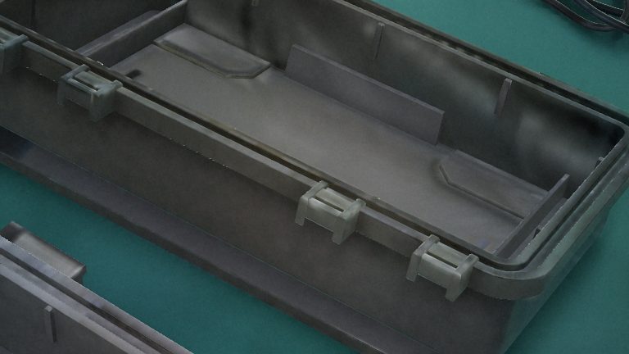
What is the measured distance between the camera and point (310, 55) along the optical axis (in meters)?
0.447

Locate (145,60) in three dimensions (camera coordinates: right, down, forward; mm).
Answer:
(-52, -36, 447)

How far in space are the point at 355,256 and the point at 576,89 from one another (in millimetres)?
98

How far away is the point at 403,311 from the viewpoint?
1.179 feet

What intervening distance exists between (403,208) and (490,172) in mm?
36

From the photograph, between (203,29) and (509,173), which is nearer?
(509,173)

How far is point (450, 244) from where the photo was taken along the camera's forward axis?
345mm

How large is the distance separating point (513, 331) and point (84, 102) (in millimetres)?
122

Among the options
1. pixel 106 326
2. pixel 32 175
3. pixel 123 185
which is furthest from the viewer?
pixel 32 175

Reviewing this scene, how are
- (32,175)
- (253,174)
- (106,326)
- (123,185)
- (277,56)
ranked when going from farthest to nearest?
(277,56)
(32,175)
(123,185)
(253,174)
(106,326)

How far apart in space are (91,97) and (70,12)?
72 millimetres

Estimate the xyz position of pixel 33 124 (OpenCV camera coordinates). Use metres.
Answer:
(-0.077, -0.014, 0.399)

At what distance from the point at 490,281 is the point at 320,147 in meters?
0.102

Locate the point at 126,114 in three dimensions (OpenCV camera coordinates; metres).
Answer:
(-0.048, -0.016, 0.372)

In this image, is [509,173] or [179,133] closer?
[179,133]

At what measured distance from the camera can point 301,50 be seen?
0.448m

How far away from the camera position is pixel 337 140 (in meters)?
0.429

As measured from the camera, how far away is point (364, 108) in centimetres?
44.4

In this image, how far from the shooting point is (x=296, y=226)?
36.6cm

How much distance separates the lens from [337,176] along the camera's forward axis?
0.413m

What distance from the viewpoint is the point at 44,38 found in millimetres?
387

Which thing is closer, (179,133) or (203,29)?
(179,133)

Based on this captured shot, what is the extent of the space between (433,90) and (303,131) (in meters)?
0.041
